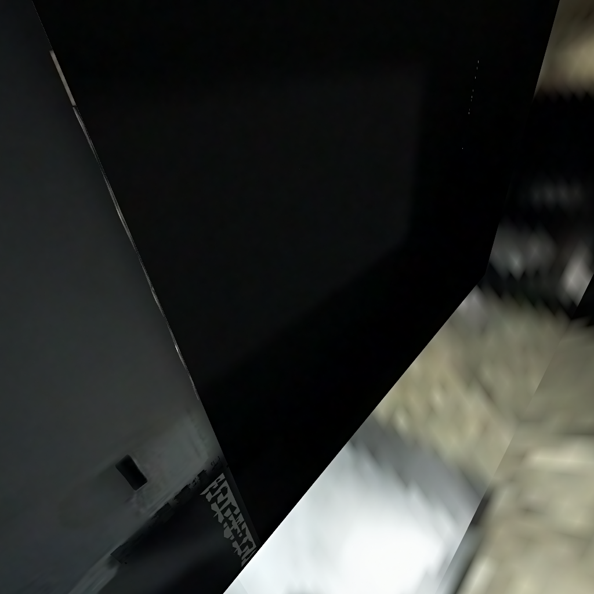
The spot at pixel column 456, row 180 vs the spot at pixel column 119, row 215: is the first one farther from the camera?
yes

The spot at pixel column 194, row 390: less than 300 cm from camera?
yes

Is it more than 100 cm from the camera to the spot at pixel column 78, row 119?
no

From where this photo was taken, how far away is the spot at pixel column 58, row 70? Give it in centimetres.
roughly 62 cm

